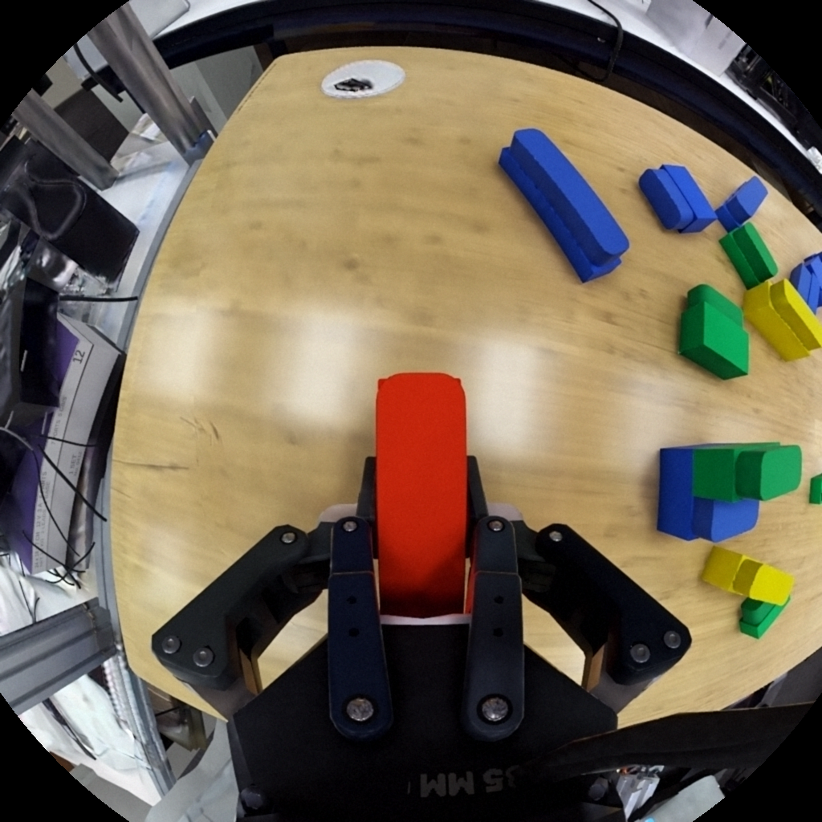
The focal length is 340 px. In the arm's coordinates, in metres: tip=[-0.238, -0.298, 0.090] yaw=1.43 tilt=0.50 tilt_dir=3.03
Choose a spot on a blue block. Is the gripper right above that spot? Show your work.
Blue block: at (681, 522)
Going straight down, the gripper lands at: (419, 475)
Gap right in the image ≈ 0.181 m
Gap up in the image ≈ -0.046 m
Image right, in the arm's axes = (cos(yaw), sin(yaw)) = (cos(1.43), sin(1.43)) = (0.140, 0.990)
Image up, in the arm's axes = (-sin(yaw), cos(yaw)) = (-0.990, 0.140)
Move = gap right × image right + gap up × image up = 0.181 × (0.140, 0.990) + (-0.046) × (-0.990, 0.140) = (0.071, 0.173) m
New position = tip + move = (-0.238, -0.298) + (0.071, 0.173) = (-0.167, -0.125) m
Distance to move = √(0.071² + 0.173²) = 0.187 m
Lined up (within 0.02 m)? 0.187 ≥ 0.02, so no
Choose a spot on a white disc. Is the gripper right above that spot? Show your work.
White disc: at (366, 75)
Going straight down, the gripper lands at: (419, 475)
Gap right in the image ≈ -0.054 m
Gap up in the image ≈ 0.395 m
Image right, in the arm's axes = (cos(yaw), sin(yaw)) = (cos(1.43), sin(1.43)) = (0.140, 0.990)
Image up, in the arm's axes = (-sin(yaw), cos(yaw)) = (-0.990, 0.140)
Move = gap right × image right + gap up × image up = -0.054 × (0.140, 0.990) + 0.395 × (-0.990, 0.140) = (-0.399, 0.002) m
New position = tip + move = (-0.238, -0.298) + (-0.399, 0.002) = (-0.637, -0.296) m
Distance to move = √((-0.399)² + 0.002²) = 0.399 m
Lined up (within 0.02 m)? 0.399 ≥ 0.02, so no
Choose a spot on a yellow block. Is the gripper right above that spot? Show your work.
Yellow block: at (781, 331)
Going straight down, the gripper lands at: (419, 475)
Gap right in the image ≈ 0.360 m
Gap up in the image ≈ 0.112 m
Image right, in the arm's axes = (cos(yaw), sin(yaw)) = (cos(1.43), sin(1.43)) = (0.140, 0.990)
Image up, in the arm's axes = (-sin(yaw), cos(yaw)) = (-0.990, 0.140)
Move = gap right × image right + gap up × image up = 0.360 × (0.140, 0.990) + 0.112 × (-0.990, 0.140) = (-0.060, 0.372) m
New position = tip + move = (-0.238, -0.298) + (-0.060, 0.372) = (-0.298, 0.074) m
Distance to move = √((-0.060)² + 0.372²) = 0.377 m
Lined up (within 0.02 m)? 0.377 ≥ 0.02, so no
